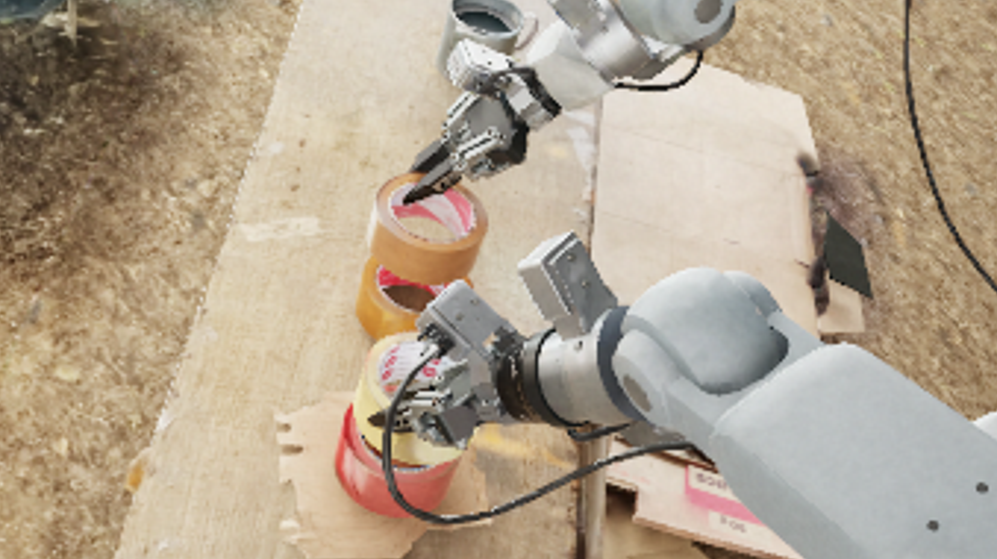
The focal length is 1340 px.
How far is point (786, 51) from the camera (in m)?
2.257
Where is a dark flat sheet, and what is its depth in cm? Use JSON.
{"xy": [836, 245], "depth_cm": 192.4}
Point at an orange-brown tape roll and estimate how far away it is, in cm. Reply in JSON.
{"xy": [389, 236], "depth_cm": 117.1}
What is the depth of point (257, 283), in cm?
124.6
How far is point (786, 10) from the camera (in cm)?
234.9
